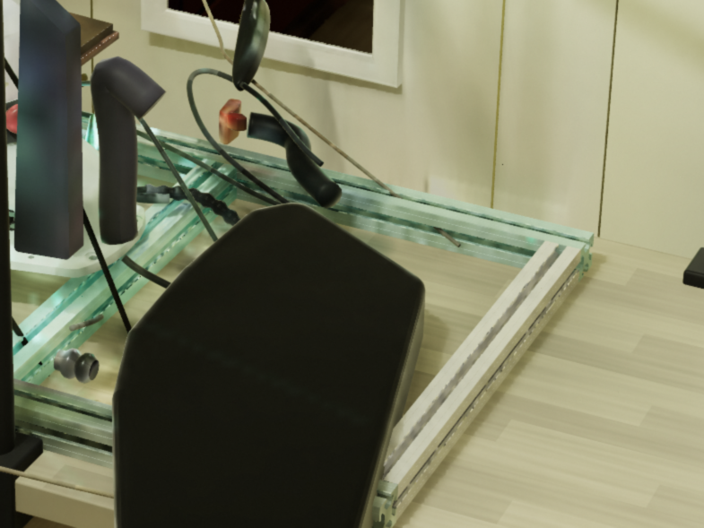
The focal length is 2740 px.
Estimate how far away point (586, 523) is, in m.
2.250
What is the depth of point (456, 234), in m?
2.651
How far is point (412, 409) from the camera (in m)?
2.325
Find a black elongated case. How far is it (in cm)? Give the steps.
Position in the image: (332, 326)
Opposite edges: (120, 365), (415, 365)
Span in the image = 415 - 120 = 295 px
Actual span: about 25.3 cm
Distance = focal length * actual span / span in the image = 2740 * 25.3 / 295 = 235.0 cm
